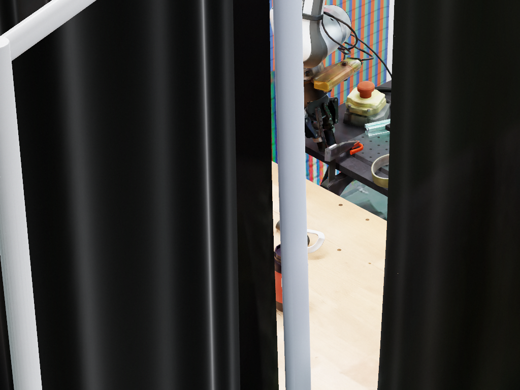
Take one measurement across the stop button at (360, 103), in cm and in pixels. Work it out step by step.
Real size: about 10.5 cm
Endpoints: (345, 101), (389, 107)
Apparent size = sqrt((389 - 345)^2 + (107 - 101)^2) = 44 px
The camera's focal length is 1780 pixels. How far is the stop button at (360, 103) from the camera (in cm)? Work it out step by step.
Distance from the camera = focal length * real size / apparent size = 1780 * 10.5 / 44 = 424.8 cm
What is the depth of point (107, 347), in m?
2.167
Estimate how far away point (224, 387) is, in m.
2.698
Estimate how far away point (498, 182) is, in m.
2.923
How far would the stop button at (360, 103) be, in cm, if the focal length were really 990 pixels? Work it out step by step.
Distance from the camera = focal length * real size / apparent size = 990 * 10.5 / 44 = 236.2 cm
